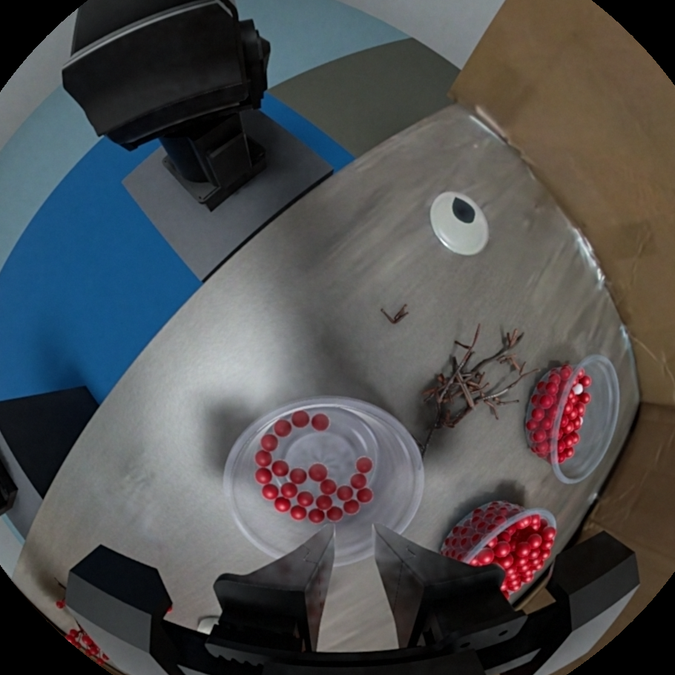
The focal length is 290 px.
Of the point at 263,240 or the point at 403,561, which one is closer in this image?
the point at 403,561

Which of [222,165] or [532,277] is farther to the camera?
[532,277]

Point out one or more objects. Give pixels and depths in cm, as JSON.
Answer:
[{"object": "white oval disc", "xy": [465, 221], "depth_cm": 21.4}]

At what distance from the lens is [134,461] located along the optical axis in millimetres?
176

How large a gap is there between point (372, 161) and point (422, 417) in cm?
21.5

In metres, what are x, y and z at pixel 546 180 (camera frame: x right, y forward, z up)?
(0.243, 0.233, 0.180)

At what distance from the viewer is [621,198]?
0.166 m

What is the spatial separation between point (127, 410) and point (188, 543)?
12.6 cm

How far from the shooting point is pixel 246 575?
0.063m

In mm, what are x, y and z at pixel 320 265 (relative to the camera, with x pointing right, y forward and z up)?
(-13, 201, 52)

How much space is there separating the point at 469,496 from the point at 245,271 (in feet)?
0.885

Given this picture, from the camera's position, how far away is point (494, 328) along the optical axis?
0.220m

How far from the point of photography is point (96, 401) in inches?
14.65

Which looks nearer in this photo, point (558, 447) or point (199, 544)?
point (199, 544)

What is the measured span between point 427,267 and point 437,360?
73 mm

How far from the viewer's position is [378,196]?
209mm

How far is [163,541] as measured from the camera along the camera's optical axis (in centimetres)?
17.5

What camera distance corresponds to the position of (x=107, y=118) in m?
0.061
